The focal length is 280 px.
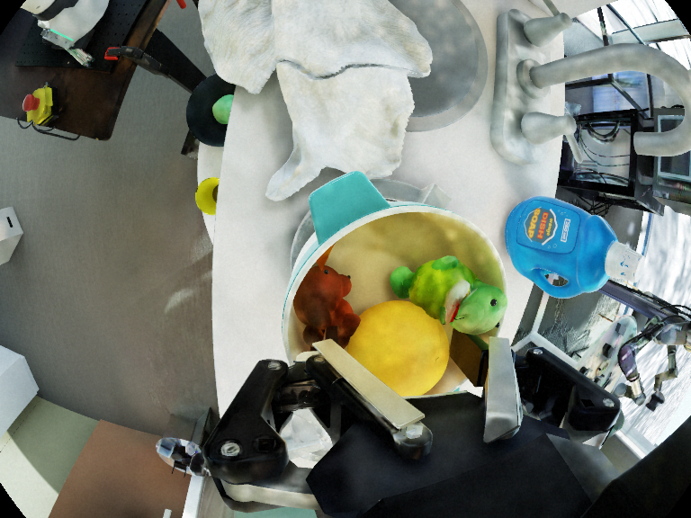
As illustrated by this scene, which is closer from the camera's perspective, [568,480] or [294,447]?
[568,480]

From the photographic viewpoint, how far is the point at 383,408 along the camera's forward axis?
0.070m

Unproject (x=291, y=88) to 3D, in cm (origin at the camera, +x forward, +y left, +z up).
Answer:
(14.0, 3.1, 9.7)

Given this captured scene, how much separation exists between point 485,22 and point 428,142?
0.144 m

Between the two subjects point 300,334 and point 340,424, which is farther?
point 300,334

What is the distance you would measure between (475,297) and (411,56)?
0.578 ft

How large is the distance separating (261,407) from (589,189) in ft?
5.751

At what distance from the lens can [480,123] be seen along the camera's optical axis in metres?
0.198

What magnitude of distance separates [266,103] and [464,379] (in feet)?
0.733

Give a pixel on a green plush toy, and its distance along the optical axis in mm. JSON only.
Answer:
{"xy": [444, 285], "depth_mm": 152}

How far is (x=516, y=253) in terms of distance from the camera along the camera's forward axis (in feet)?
0.687

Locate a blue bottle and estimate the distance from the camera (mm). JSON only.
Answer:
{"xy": [581, 244], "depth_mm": 146}

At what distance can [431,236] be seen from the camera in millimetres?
186

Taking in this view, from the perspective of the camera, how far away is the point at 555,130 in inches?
6.05

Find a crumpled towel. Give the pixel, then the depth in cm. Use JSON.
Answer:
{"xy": [346, 120], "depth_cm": 14.8}

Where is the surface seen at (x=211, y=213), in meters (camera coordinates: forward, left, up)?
(0.530, 0.272, 0.093)

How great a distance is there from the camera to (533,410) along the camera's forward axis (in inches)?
3.76

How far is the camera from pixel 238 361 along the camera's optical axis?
0.222 metres

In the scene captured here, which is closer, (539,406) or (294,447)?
(539,406)

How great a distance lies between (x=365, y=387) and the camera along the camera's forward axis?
0.081 meters
